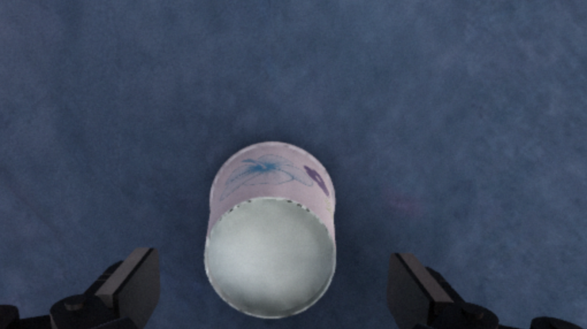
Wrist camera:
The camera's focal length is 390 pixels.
What distance is the paper cup near [292, 194] from the camera at?
A. 154 mm
B. 73 mm
A
left/right + up/down from the gripper axis to the paper cup near [292, 194]
A. right by 8 mm and up by 26 mm
B. right by 8 mm and down by 26 mm
A
Should the end effector go left or right so it's aligned with pixel [555, 131]?
A. left
B. right
B
From the tips of the fingers, how far forward along the approach axis is pixel [139, 82]?
A. 85 mm
B. 150 mm
A
What is the two-direction offset between the gripper axis and pixel [139, 82]?
A. right by 75 mm and down by 71 mm
B. left by 75 mm and down by 71 mm
C. left by 75 mm and up by 71 mm
D. right by 75 mm and up by 71 mm
C
